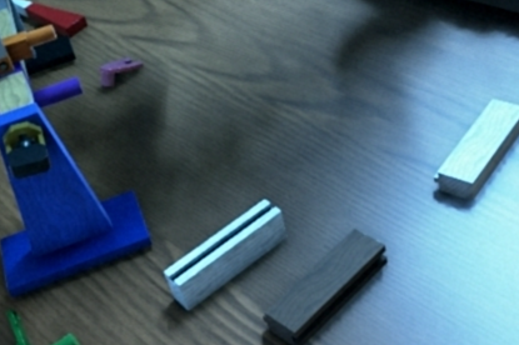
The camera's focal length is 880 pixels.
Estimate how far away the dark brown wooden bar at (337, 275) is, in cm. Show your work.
Physical span ~ 10.3 cm
Edge pixels: (277, 335), (375, 239)
Span in pixels = sqrt((375 - 277)**2 + (335 - 239)**2) = 137 px
Distance from the camera = focal length * physical span / span in pixels = 880 * 10.3 / 137 = 66.2 cm
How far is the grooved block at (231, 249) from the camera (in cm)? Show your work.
Physical span ~ 10.4 cm
Edge pixels: (172, 294), (281, 212)
Span in pixels = sqrt((281 - 172)**2 + (294 - 212)**2) = 136 px
Distance from the camera = focal length * physical span / span in pixels = 880 * 10.4 / 136 = 67.3 cm
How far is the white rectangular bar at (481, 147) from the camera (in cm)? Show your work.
Physical span ~ 3.4 cm
Edge pixels: (465, 136), (500, 161)
Span in pixels = sqrt((500 - 465)**2 + (161 - 136)**2) = 43 px
Distance from the camera = focal length * physical span / span in pixels = 880 * 3.4 / 43 = 69.6 cm
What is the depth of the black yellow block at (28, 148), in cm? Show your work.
Physical span ~ 2.8 cm
Edge pixels: (6, 154), (44, 145)
Span in pixels = sqrt((44 - 6)**2 + (154 - 145)**2) = 39 px
Distance from the camera = focal length * physical span / span in pixels = 880 * 2.8 / 39 = 63.2 cm
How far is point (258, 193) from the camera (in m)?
0.75
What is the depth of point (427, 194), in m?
0.71
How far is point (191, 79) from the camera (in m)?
0.90
